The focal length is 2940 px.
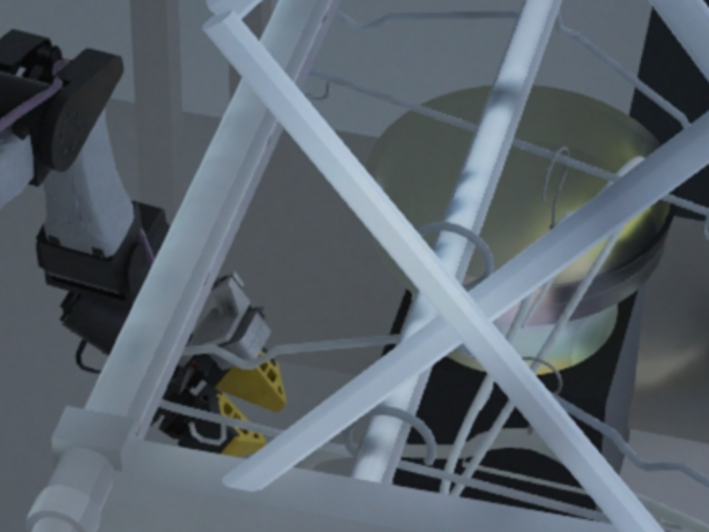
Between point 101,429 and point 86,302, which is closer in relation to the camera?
point 101,429

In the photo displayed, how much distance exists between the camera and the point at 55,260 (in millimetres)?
2432

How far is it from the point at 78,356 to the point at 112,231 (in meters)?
0.15

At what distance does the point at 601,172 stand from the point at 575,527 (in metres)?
0.92

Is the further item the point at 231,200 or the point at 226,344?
the point at 226,344

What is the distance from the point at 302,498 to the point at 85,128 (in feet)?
3.00

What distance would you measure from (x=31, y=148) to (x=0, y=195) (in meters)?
0.04

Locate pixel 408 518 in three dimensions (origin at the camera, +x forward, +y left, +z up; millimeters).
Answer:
(1360, -25, -116)

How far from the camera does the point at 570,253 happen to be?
122.8 centimetres

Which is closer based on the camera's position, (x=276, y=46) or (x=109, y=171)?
(x=276, y=46)

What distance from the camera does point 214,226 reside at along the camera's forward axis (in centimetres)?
150.9

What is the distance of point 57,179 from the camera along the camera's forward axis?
7.666 feet

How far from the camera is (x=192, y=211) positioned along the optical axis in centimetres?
151.0

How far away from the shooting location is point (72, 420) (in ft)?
4.56

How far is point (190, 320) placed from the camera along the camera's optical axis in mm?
1530

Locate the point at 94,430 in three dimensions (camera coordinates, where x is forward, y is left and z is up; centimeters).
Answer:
(138.6, 12.2, -7.8)

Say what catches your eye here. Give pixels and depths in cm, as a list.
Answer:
- white hanger (558,326): 241.4 cm

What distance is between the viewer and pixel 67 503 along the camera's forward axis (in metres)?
1.35
